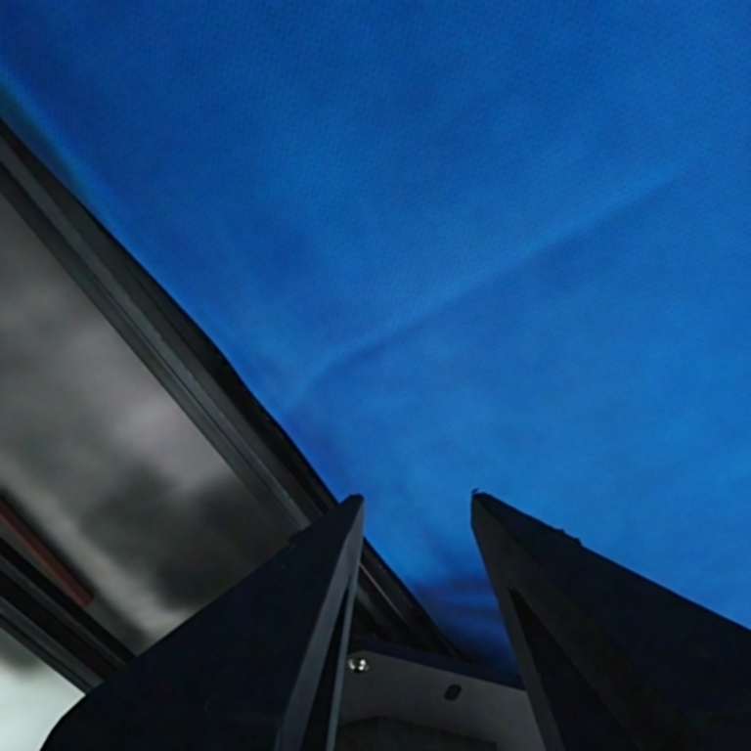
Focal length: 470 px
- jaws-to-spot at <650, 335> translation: 3.4 in to the right; 0.8 in up; 2.4 in forward
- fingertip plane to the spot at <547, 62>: 2.7 in
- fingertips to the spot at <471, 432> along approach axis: 2.5 in
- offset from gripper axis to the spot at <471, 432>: 1.1 in to the right; 0.9 in down
